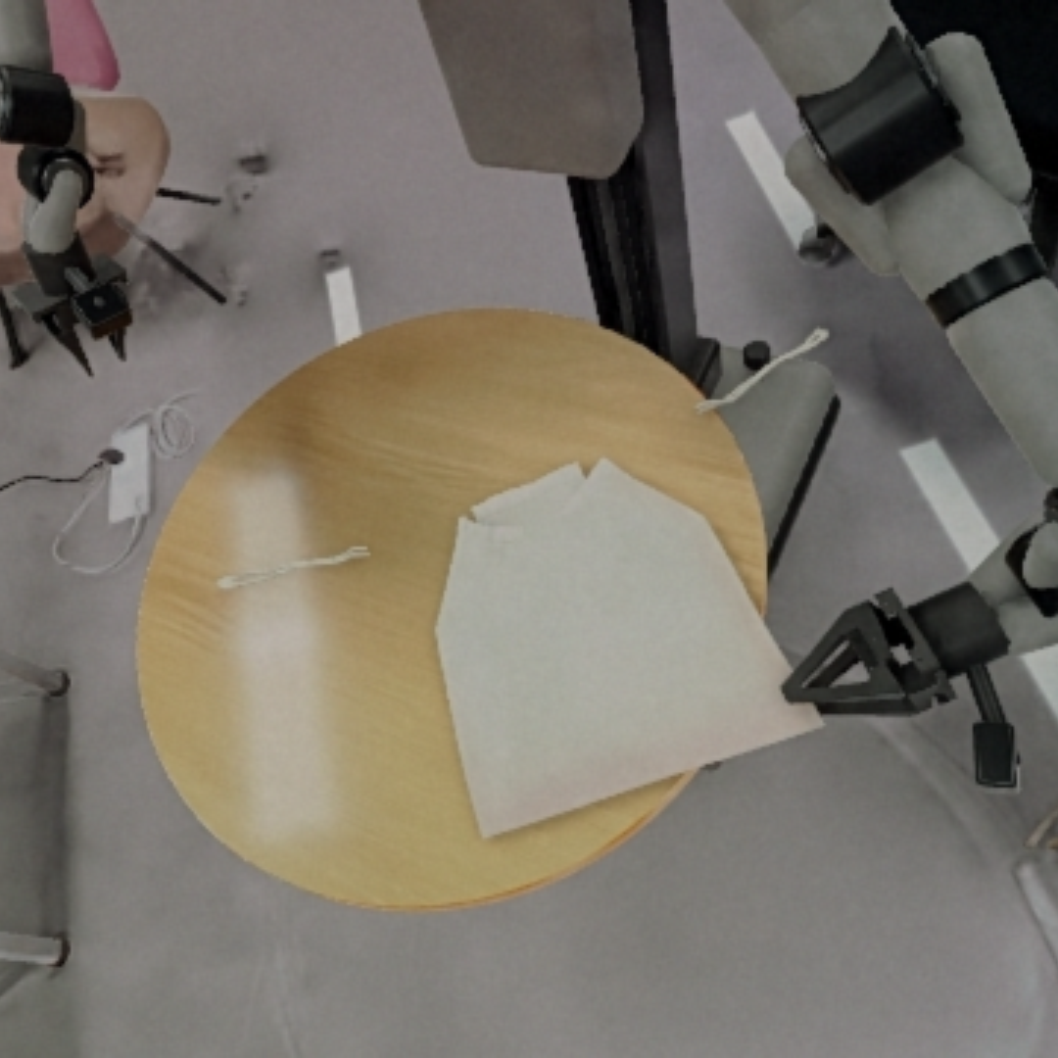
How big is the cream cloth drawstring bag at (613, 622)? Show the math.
Physical span: about 25.7 cm
Edges: (444, 679), (740, 580)
Span in pixels = sqrt((740 - 444)^2 + (679 - 580)^2) = 312 px
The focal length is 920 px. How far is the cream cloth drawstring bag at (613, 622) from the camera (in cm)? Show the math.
Distance from the camera = focal length * physical span / span in pixels = 920 * 25.7 / 312 = 75.8 cm
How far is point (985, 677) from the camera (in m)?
0.627
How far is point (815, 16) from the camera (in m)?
0.532
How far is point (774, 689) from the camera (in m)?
0.694
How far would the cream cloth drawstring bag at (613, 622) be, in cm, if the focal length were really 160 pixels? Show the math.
Distance from the camera = focal length * physical span / span in pixels = 160 * 25.7 / 312 = 13.2 cm
